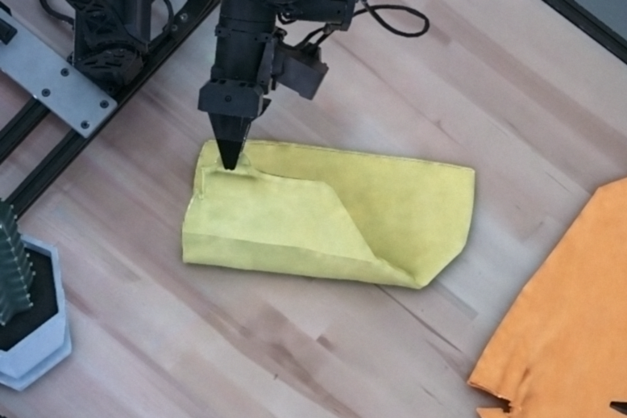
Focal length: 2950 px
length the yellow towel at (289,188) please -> around 0.29 metres
